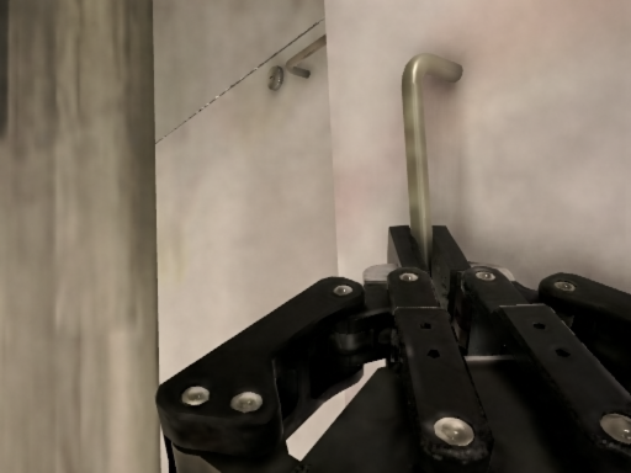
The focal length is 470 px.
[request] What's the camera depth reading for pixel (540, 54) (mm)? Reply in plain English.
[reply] Somewhere near 153 mm.
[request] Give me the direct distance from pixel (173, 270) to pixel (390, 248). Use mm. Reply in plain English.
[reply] I get 571 mm.
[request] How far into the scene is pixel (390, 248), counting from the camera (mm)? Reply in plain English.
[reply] Its depth is about 164 mm.
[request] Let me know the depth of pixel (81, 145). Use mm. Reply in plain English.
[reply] 790 mm or so.
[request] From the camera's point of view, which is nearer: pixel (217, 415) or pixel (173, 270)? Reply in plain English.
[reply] It's pixel (217, 415).
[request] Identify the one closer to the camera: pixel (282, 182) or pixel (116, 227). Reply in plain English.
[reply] Looks like pixel (282, 182).
